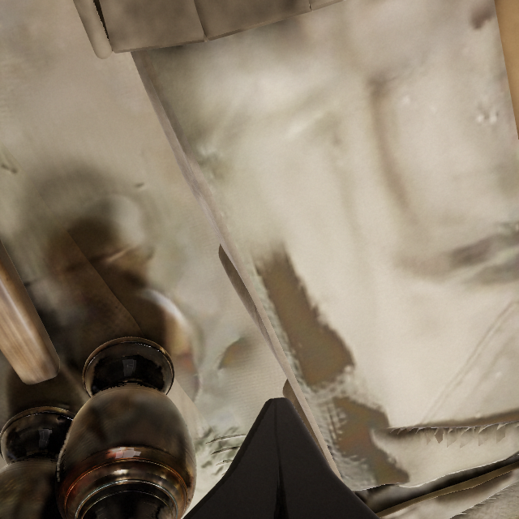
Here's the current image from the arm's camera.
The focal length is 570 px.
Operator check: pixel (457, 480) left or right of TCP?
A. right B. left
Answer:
A
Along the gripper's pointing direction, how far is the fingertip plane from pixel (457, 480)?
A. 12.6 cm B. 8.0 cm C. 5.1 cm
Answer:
B
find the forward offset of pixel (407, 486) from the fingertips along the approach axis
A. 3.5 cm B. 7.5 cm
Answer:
B
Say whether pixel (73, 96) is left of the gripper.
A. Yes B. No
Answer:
A
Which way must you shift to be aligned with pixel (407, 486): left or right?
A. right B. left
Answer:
A
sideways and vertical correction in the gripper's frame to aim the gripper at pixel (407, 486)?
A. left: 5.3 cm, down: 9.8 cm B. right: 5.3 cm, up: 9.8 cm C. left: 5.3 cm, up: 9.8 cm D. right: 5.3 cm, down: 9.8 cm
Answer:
D
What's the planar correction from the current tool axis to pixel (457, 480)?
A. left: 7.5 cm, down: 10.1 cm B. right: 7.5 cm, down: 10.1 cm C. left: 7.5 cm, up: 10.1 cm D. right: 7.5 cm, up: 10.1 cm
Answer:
B
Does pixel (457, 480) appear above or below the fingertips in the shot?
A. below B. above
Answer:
A
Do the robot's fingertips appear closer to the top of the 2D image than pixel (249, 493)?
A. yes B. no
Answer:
A
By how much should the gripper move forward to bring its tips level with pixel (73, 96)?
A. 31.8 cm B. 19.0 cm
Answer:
A
